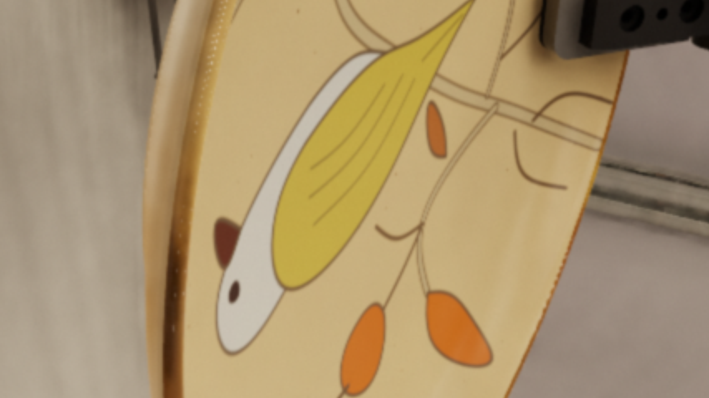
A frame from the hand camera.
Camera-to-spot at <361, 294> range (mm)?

284 mm.

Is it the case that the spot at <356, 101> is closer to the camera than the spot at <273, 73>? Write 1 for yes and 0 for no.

0

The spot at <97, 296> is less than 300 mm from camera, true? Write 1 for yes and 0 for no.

0

